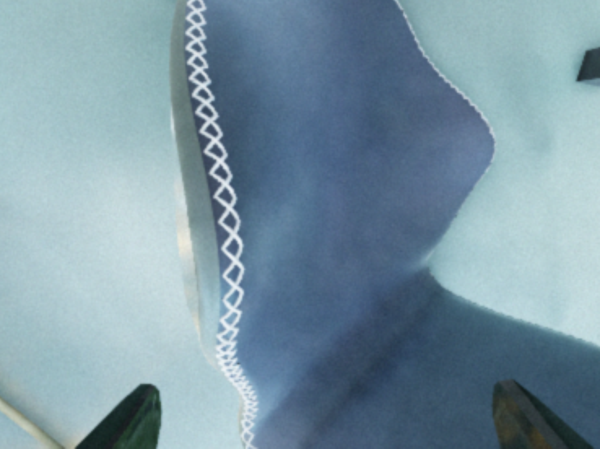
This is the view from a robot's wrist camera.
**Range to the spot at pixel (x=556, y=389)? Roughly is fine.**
The estimated depth of the spot at pixel (x=556, y=389) from the camera is 35 cm.

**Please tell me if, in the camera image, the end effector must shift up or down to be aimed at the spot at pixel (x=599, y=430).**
Seen from the hand camera, aiming at the spot at pixel (x=599, y=430) calls for a shift down.

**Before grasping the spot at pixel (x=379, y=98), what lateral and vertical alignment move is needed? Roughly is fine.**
For the TCP to aim directly at the spot at pixel (x=379, y=98), the required in-plane correction is 7 cm right and 12 cm up.

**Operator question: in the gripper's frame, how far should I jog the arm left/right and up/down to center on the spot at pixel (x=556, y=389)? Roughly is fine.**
The alignment correction needed for the spot at pixel (x=556, y=389) in the gripper frame is 24 cm right and 17 cm down.

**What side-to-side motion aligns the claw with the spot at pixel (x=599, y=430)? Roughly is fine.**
To line the gripper up with the spot at pixel (x=599, y=430), it needs to move 24 cm right.

